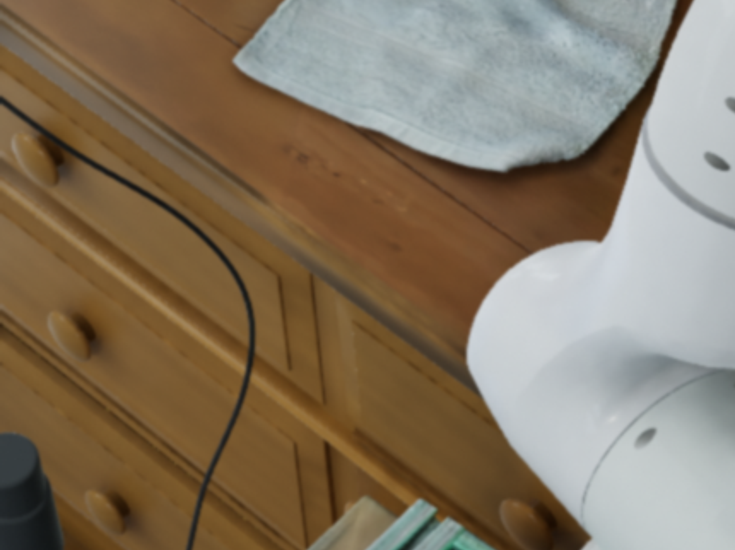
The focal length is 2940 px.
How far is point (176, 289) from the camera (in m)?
2.126
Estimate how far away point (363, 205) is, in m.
1.837
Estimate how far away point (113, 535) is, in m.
2.515
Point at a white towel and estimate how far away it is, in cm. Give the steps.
Position in the image: (382, 57)
Edge pixels: (284, 0), (640, 88)
Size in pixels = sqrt((640 - 284)**2 + (88 - 0)**2) = 367 px
Real size ~ 24.6 cm
Depth = focal length * real size / size in pixels = 2940 * 24.6 / 367 = 197.1 cm
